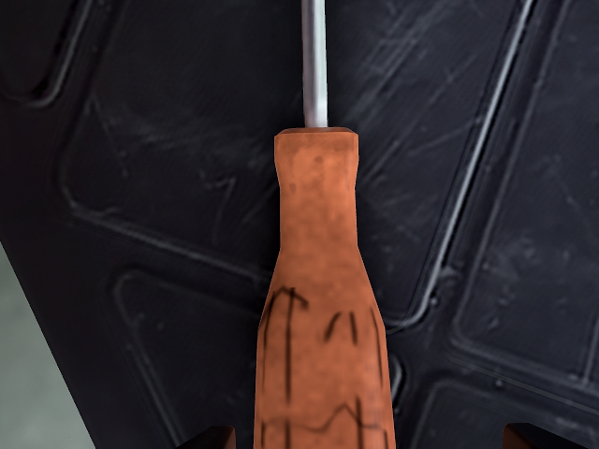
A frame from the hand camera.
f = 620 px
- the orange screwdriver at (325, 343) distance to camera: 12.8 cm
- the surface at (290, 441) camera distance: 12.7 cm
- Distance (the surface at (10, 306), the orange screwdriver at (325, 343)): 77.5 cm
